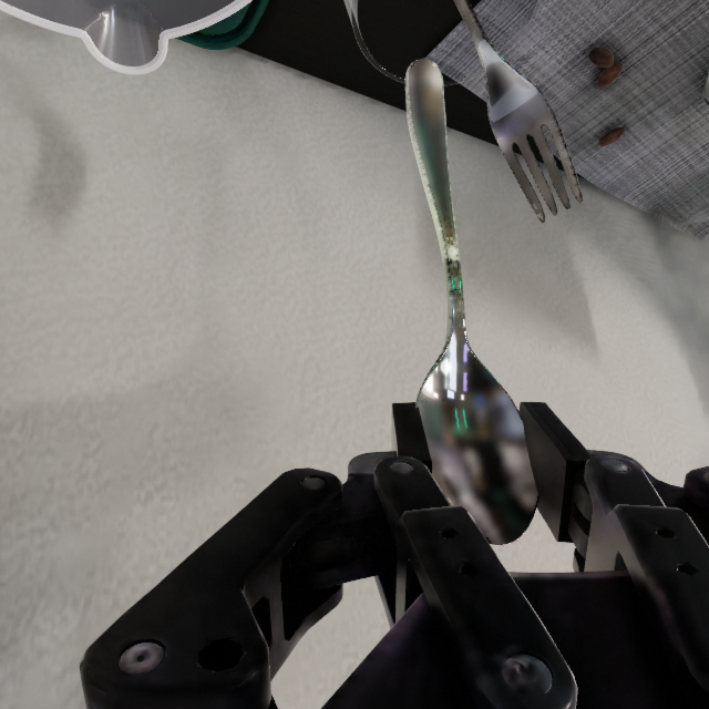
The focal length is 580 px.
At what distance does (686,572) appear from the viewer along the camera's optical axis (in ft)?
0.283

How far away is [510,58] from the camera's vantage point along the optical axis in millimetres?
357

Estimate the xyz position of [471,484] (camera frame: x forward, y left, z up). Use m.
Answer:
(0.155, -0.031, -0.035)

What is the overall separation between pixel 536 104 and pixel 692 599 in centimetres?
19.9

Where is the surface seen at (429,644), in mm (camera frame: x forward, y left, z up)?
(80, -10, -40)

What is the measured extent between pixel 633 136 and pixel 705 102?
47 mm

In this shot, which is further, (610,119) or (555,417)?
(610,119)

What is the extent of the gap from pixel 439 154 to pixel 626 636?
0.512 feet

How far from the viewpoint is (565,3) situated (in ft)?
1.073

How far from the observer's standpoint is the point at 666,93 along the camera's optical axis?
0.391 meters

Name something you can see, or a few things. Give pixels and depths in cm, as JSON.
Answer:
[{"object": "silver spoon", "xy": [495, 491], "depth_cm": 15.4}, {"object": "silver fork", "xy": [523, 102], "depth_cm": 23.0}]

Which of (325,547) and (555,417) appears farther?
(555,417)

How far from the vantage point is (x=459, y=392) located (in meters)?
0.170

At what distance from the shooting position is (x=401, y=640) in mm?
81

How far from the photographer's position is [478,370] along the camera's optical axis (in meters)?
0.170

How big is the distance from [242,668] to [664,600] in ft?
0.185

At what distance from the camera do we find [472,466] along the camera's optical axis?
16.0 centimetres

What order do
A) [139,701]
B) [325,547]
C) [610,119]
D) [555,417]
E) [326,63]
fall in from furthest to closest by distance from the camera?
[610,119] > [326,63] > [555,417] > [325,547] > [139,701]
